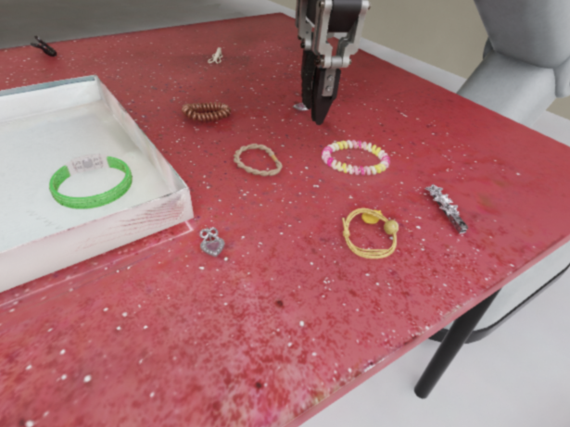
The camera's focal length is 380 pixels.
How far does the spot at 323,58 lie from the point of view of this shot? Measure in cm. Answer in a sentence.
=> From the lens, the spot at 323,58 is about 33.1 cm away.
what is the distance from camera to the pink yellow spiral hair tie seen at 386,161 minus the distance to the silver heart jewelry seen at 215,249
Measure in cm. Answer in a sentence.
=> Subtracting the depth of the silver heart jewelry seen at 215,249 from that of the pink yellow spiral hair tie seen at 386,161 gives 10.7 cm.
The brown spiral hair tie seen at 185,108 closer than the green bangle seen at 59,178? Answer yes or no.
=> No
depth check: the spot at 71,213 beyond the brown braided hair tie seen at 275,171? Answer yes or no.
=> No
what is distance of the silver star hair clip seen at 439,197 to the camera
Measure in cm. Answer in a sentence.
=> The z-distance from the camera to the silver star hair clip seen at 439,197 is 38.1 cm.
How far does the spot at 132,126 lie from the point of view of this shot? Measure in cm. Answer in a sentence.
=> The distance between the lens and the spot at 132,126 is 43.7 cm.
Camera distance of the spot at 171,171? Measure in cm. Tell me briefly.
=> The spot at 171,171 is at a depth of 36.4 cm.
